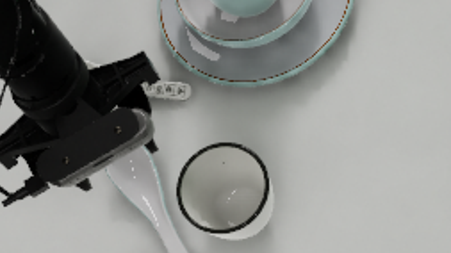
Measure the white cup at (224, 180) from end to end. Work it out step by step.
True size ≈ 7.9 cm
Edge pixels: (224, 142), (224, 238)
Apparent size = 238 - 142 = 96 px
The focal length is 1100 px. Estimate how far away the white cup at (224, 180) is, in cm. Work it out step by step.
Depth = focal length · true size / apparent size = 1100 · 7.9 / 96 = 90.5 cm
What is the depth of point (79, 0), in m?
1.08
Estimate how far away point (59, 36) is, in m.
0.81
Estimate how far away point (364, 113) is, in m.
0.94
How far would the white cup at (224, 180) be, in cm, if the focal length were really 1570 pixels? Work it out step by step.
Depth = focal length · true size / apparent size = 1570 · 7.9 / 96 = 129.2 cm
